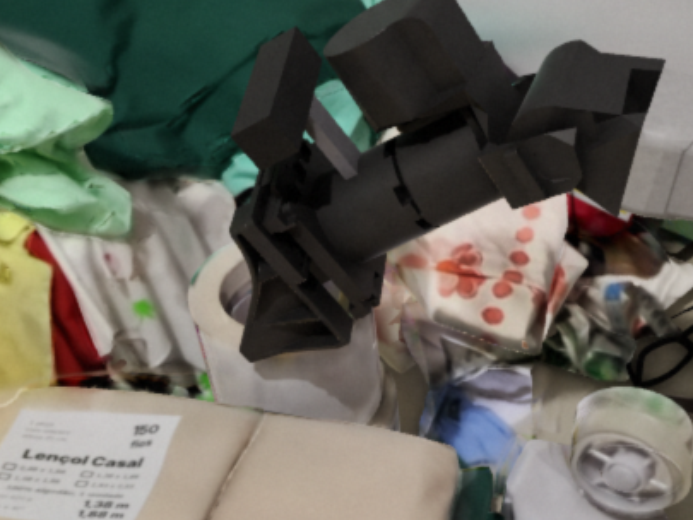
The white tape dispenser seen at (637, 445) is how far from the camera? about 0.786m
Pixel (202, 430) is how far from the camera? about 0.758m
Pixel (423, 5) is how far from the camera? about 0.609m
